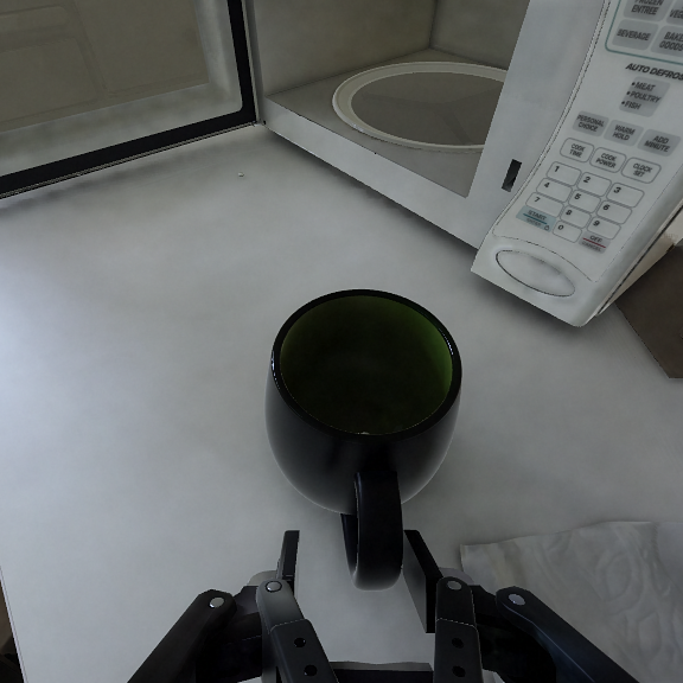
Tell me whether the black mug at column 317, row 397 is left or right of the end effector.
Left

Tell me whether the spot at column 472, row 537 is left or right of the end effector.
Right

Tell me whether the flat brown hexagon @ column 662, row 307 is left or right of the end effector.
Right

Tell me whether the spot at column 597, row 624 is left or right of the end effector.
Right

Tell me whether the spot at column 657, row 158 is left or right of the end effector.
Right

Quick check: fingertips to the flat brown hexagon @ column 662, row 307, along the approach axis, how far? Roughly is fine.
17 centimeters

What is the depth value of the black mug? Roughly is fine.
27 centimeters

